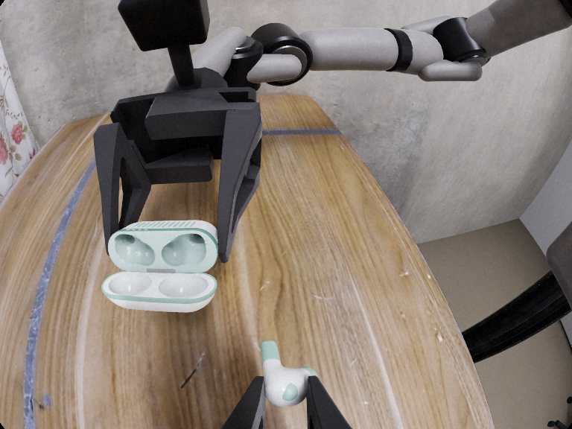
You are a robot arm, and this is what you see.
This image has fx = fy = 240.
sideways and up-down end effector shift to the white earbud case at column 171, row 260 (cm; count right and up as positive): -6, 3
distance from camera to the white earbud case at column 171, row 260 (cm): 11
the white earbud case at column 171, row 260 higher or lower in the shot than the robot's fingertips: higher
